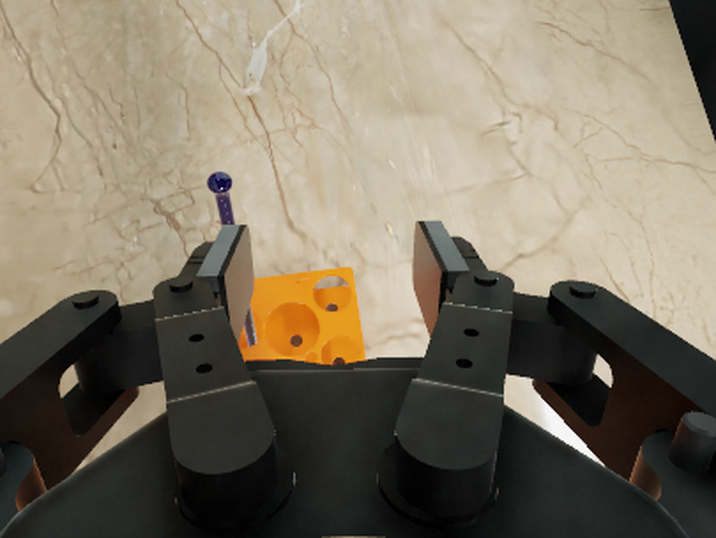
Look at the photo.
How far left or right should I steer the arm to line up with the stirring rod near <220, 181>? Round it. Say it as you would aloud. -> Four centimetres left.
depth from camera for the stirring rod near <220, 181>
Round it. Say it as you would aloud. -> Twenty-one centimetres.
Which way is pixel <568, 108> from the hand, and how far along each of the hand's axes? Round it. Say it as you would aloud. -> Seventeen centimetres right / zero centimetres up / twenty-seven centimetres forward.
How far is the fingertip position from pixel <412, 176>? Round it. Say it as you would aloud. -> Twenty-four centimetres.
